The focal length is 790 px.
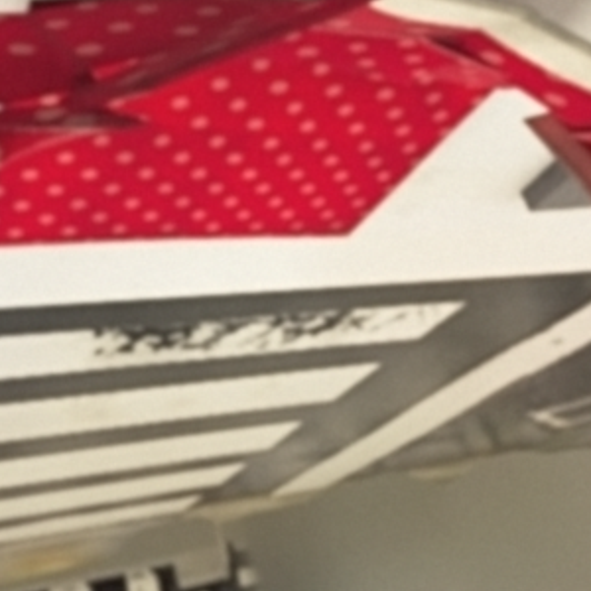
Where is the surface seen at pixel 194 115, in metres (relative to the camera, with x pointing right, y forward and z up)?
(-0.058, 0.441, 0.104)

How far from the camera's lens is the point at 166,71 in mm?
197

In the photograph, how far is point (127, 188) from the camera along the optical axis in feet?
1.624

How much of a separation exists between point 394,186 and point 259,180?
0.384 feet

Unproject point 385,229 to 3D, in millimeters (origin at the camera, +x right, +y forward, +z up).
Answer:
(75, 678, 58)

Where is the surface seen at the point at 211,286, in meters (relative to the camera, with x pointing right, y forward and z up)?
(-0.074, 0.695, 0.010)

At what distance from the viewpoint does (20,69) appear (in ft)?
0.766

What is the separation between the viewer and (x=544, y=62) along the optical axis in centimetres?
29.8

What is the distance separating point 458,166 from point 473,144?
2.9cm

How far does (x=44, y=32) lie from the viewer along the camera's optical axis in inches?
10.41

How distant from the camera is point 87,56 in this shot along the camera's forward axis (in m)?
0.242

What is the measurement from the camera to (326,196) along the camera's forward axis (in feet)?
1.903

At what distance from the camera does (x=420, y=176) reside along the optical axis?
23.73 inches

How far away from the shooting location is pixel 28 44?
25.1 centimetres

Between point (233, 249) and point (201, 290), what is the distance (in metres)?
0.077
